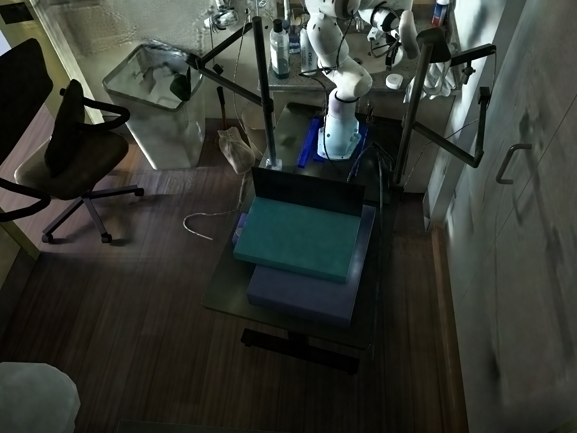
Input: length the tied bag please
(in feet)
Output: The real-world length of the tied bag comes to approximately 1.0 ft.
Input: need width of the teal rectangular block
(in feet)
Output: Side to side, the width of the teal rectangular block is about 1.3 ft.
Input: Could you estimate how far the office chair at (76, 175) is from the camera? (in feet)
Output: In this image, the depth of the office chair at (76, 175) is roughly 8.0 ft.
